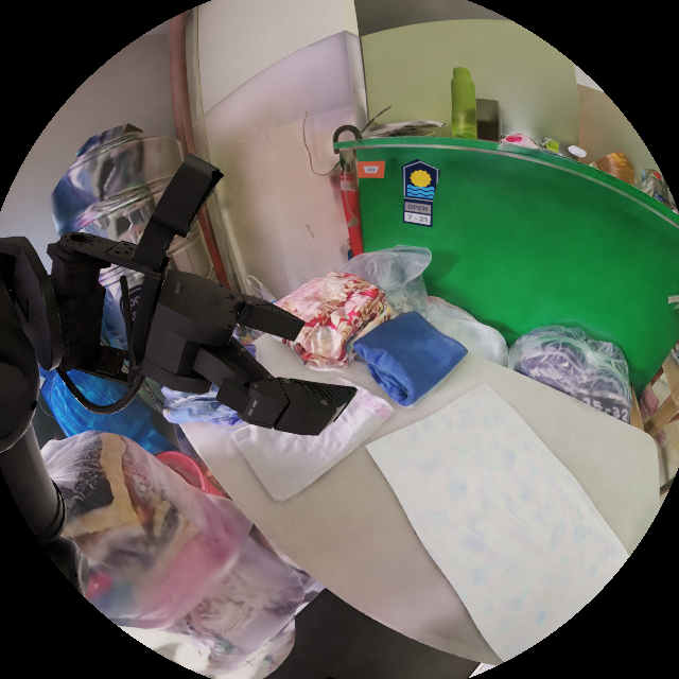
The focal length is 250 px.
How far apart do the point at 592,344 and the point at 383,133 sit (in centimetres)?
83.5

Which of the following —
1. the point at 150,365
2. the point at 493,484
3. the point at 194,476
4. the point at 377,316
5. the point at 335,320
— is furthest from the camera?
the point at 194,476

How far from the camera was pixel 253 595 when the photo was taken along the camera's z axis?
0.284 meters

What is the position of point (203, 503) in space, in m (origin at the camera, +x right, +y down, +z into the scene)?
(-0.300, 0.360, 0.409)

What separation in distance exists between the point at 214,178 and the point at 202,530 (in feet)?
1.668

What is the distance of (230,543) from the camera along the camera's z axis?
0.339m

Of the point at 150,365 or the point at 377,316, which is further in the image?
the point at 377,316

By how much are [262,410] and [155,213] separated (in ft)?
0.429

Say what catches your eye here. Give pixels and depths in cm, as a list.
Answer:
- folded blue cloth [416,367]: 50.0 cm
- white cloth [466,474]: 34.7 cm

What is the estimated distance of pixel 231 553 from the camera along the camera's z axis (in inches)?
12.68

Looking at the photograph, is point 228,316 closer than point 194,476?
Yes

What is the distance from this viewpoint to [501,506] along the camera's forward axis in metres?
0.288

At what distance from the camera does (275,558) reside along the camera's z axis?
411mm

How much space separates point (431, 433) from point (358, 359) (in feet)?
0.817

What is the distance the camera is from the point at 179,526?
26.6 centimetres

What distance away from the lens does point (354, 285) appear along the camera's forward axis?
2.110 ft

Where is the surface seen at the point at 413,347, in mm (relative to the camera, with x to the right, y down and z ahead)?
(169, 18, 557)

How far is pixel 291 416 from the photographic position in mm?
144
